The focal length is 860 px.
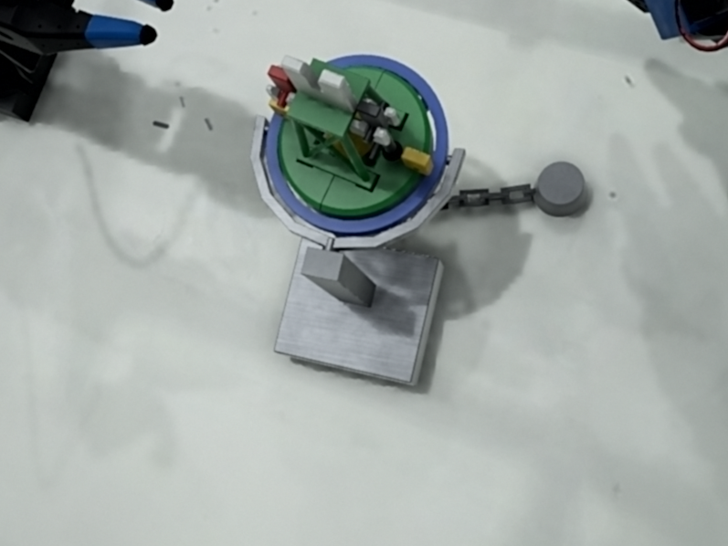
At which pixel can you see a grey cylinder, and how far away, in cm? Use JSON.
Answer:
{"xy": [557, 196], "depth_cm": 56.2}

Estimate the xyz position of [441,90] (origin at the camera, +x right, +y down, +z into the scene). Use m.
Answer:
(0.055, -0.129, 0.615)

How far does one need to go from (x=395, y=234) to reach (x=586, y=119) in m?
0.19

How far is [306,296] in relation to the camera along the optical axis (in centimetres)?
57.7

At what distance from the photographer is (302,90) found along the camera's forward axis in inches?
16.70

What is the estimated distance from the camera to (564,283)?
0.57 metres

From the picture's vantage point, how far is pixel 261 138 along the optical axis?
506mm

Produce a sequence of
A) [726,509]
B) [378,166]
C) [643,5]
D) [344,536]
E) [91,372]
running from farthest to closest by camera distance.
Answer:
[91,372]
[344,536]
[726,509]
[378,166]
[643,5]

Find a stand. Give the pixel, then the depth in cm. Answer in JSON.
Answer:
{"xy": [355, 288], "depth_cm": 51.7}

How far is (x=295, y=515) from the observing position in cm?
57.7

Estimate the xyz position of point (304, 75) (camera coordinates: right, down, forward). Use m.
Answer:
(-0.028, -0.091, 0.400)

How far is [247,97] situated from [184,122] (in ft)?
0.17

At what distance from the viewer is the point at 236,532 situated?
583 mm

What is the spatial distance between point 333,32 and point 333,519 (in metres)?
0.35

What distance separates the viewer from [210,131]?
0.65m

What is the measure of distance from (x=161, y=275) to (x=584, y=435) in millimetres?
319

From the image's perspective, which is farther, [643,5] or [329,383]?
[329,383]

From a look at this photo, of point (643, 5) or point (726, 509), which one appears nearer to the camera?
point (643, 5)

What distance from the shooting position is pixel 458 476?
56.0 centimetres

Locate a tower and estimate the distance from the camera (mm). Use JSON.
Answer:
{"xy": [321, 99], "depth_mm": 424}
